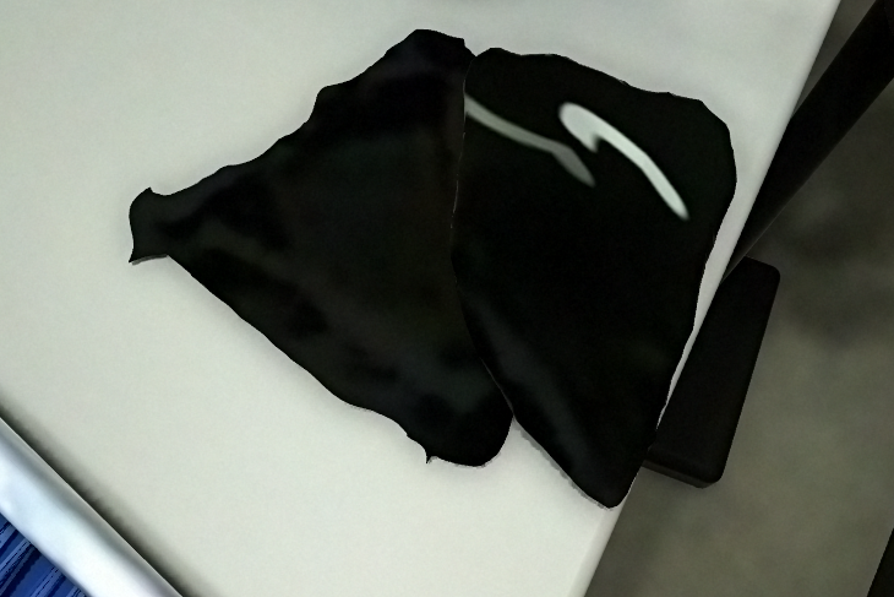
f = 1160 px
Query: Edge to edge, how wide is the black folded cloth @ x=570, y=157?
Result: 0.073 m
